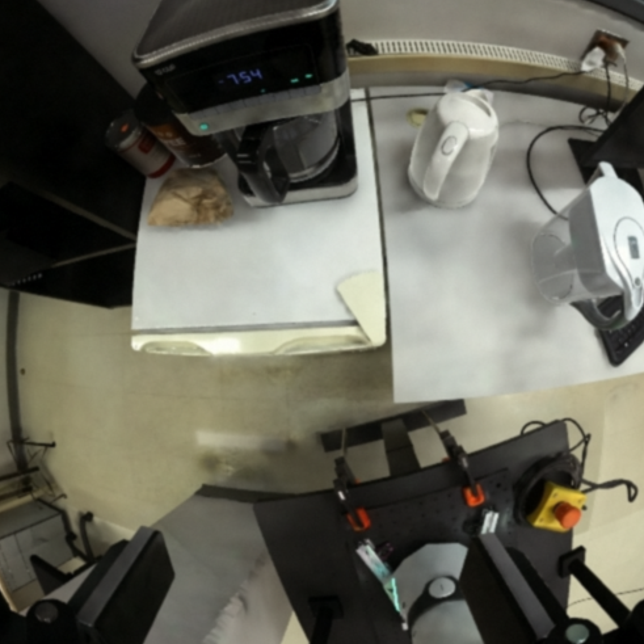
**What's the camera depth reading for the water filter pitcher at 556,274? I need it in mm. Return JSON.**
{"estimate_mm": 497}

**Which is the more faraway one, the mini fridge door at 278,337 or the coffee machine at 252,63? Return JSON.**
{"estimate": "mini fridge door"}

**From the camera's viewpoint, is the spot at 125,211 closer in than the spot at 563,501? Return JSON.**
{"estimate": false}

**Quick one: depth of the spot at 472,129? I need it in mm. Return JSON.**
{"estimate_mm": 412}

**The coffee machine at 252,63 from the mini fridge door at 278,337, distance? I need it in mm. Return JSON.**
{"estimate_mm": 398}

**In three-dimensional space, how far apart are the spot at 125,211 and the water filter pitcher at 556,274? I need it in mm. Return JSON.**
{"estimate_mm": 850}

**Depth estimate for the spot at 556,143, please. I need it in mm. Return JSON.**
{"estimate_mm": 606}

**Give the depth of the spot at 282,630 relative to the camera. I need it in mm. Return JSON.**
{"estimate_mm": 884}

